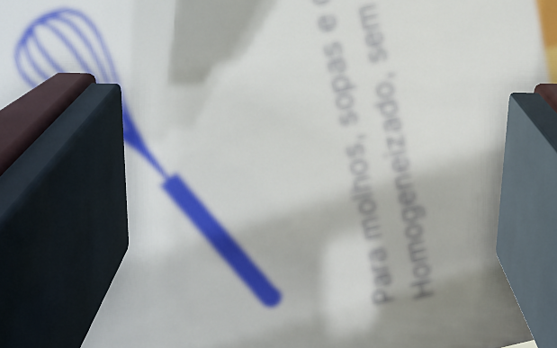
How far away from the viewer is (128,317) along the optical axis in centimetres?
13.1

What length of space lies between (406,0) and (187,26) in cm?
2.8

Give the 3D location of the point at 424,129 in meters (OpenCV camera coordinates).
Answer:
(0.019, -0.006, 0.126)

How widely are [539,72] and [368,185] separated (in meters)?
0.026

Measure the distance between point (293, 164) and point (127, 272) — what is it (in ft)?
0.086

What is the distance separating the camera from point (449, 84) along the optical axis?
124 millimetres

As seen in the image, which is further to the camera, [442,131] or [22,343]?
[442,131]

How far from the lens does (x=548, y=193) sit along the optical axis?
87 mm

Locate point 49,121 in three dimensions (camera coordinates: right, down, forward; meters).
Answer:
(-0.021, -0.005, 0.091)

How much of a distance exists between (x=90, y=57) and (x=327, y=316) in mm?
46

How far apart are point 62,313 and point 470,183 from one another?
62mm

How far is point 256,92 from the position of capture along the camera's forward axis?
0.408 feet

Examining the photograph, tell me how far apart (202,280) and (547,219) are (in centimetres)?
5.5

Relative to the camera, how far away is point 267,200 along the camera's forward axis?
0.127m

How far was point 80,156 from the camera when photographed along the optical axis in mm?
90

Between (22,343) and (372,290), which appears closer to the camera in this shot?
(22,343)

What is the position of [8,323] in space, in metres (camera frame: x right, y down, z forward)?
(-0.019, 0.010, 0.069)

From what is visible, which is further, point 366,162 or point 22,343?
point 366,162

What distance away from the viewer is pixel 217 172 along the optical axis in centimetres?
12.6

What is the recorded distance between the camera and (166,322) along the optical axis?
131mm

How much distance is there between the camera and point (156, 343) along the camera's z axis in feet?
0.432
